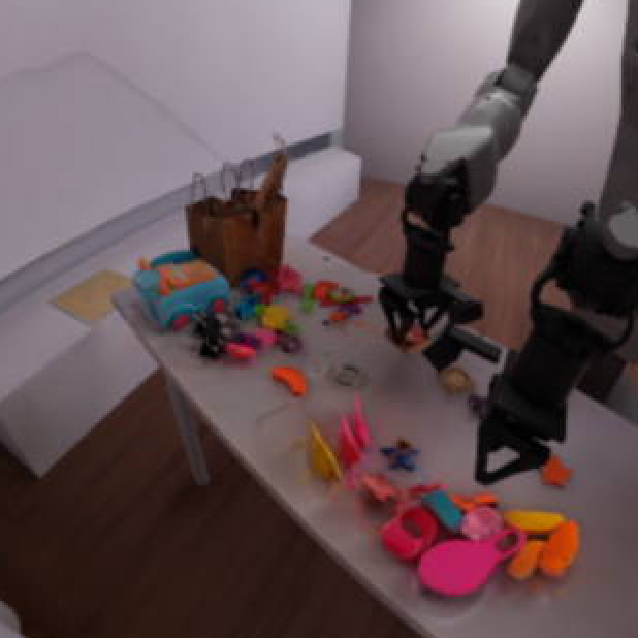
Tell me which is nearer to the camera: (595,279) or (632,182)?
(595,279)

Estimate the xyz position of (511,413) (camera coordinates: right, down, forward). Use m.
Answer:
(0.145, 0.072, 0.297)

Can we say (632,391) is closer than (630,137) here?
No

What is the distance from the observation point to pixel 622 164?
20.48 inches

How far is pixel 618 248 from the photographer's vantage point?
9.13 inches

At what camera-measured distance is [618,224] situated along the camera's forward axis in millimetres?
233

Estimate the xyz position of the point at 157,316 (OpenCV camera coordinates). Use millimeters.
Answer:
(-280, -4, 708)

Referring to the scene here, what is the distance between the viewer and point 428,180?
1.617 feet

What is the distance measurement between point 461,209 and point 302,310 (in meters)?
0.38

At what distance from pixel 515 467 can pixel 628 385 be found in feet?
2.95

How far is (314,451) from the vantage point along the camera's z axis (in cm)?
51.0

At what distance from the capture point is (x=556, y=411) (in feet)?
1.01

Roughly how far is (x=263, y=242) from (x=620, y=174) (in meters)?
0.68

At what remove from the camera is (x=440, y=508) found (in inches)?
16.57

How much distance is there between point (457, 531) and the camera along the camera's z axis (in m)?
0.42

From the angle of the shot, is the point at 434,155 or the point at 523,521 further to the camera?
the point at 434,155

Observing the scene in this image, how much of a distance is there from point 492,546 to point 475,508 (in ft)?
0.18

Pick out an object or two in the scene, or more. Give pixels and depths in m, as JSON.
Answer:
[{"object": "pink plastic brush", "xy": [469, 570], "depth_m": 0.374}, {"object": "brown paper bag", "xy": [226, 226], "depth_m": 0.775}, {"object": "blue toy phone", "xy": [211, 290], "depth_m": 0.745}]
